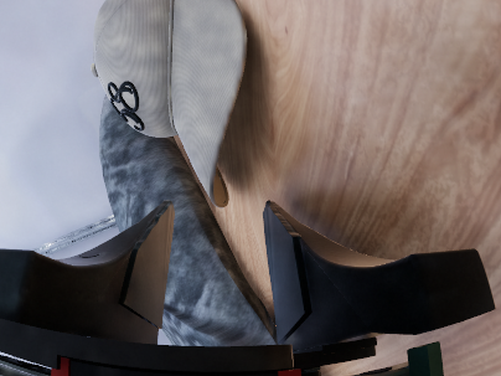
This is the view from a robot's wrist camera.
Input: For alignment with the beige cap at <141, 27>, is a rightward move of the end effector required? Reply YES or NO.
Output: NO
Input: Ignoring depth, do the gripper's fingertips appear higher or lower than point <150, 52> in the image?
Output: lower
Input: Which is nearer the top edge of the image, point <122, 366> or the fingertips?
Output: the fingertips
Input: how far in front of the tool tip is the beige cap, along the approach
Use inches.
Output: 3.8 inches
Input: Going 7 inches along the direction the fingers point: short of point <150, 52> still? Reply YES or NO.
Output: NO
